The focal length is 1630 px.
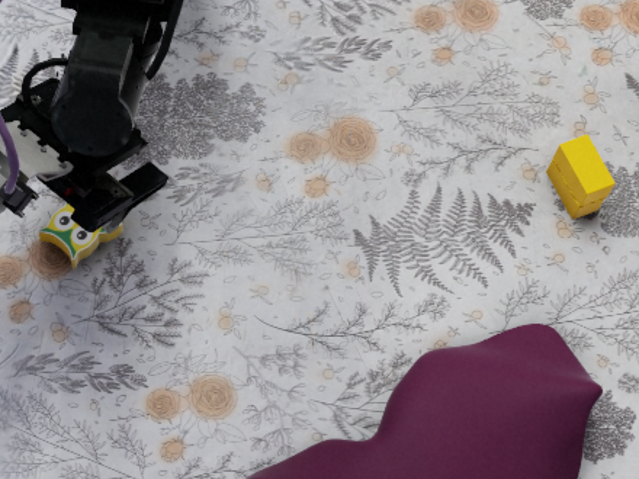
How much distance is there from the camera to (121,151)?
1229 mm

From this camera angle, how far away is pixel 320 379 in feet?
4.408

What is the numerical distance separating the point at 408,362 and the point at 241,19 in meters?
0.352

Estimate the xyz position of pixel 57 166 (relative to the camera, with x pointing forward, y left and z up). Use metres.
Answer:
(1.182, 0.192, 0.054)

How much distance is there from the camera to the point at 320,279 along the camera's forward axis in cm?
138.0

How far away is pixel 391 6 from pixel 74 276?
1.265 ft

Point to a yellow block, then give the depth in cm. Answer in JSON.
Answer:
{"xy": [568, 157], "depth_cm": 139.2}

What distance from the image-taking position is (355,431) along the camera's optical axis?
1.328m

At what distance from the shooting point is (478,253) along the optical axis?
1.404 m

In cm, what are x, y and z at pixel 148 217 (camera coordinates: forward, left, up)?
(138.7, 14.6, 2.0)

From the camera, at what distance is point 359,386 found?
4.411 ft

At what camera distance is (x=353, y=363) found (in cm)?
135.2

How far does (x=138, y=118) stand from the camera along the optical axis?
1425mm
